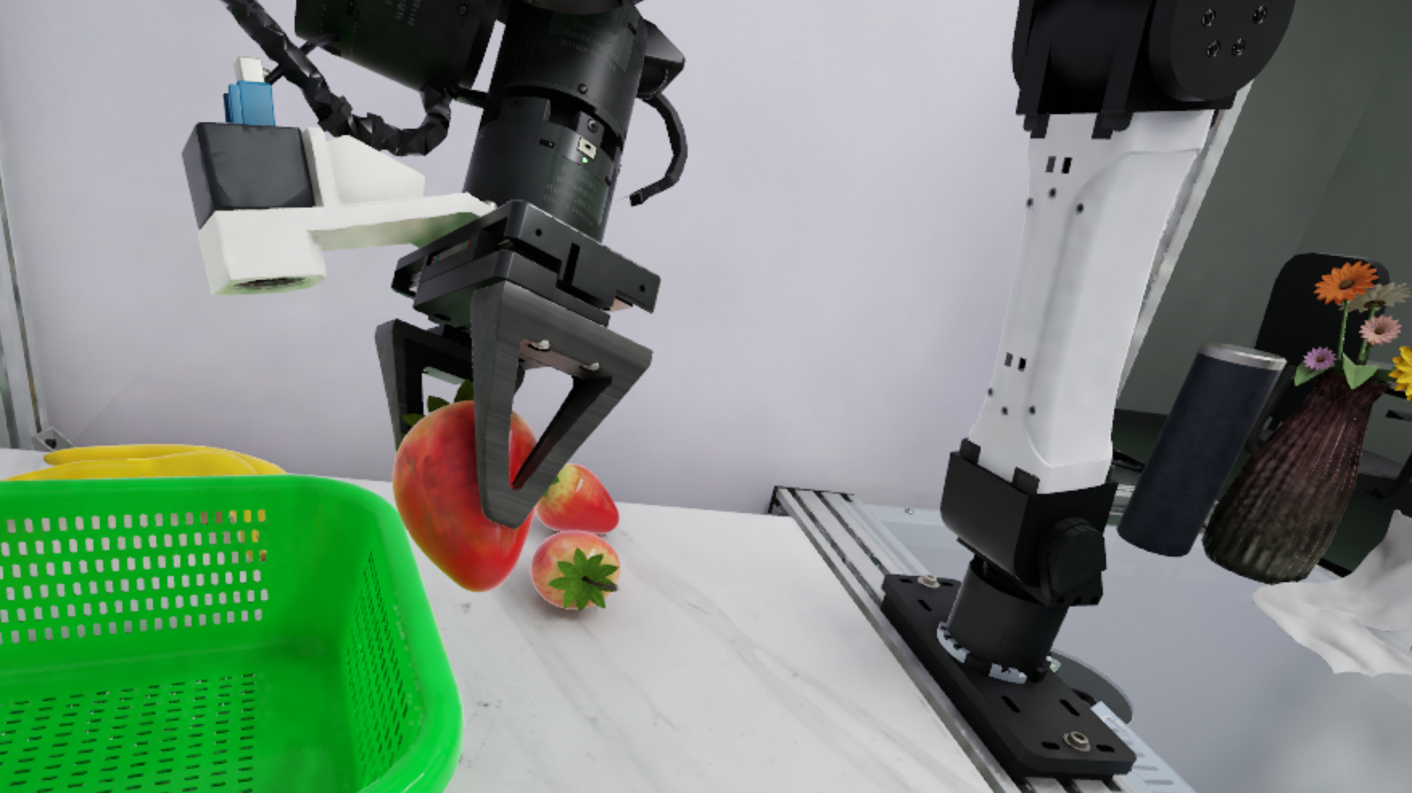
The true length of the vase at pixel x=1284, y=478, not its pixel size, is 204 mm.
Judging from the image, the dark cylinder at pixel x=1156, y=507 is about 213 mm long.
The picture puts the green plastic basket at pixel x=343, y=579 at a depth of 425 mm.
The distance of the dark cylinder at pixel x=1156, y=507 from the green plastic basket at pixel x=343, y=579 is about 784 mm.
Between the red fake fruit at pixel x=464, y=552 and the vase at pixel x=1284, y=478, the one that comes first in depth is the red fake fruit.
